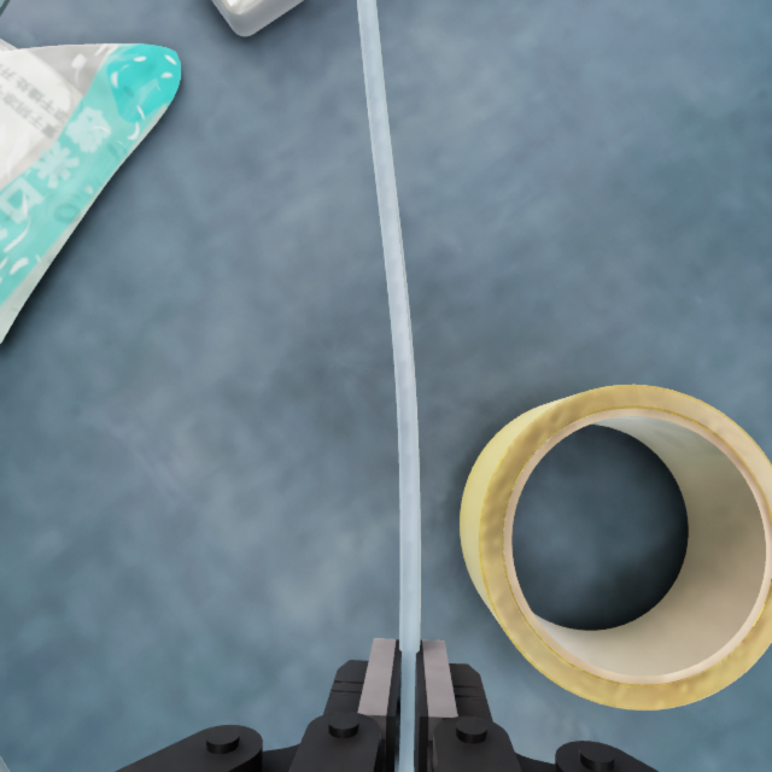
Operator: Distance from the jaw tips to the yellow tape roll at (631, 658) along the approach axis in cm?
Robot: 8.2 cm
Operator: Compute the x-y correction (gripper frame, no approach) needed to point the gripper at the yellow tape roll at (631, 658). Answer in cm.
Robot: Right by 7.5 cm, down by 2.5 cm
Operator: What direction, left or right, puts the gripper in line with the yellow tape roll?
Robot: Right
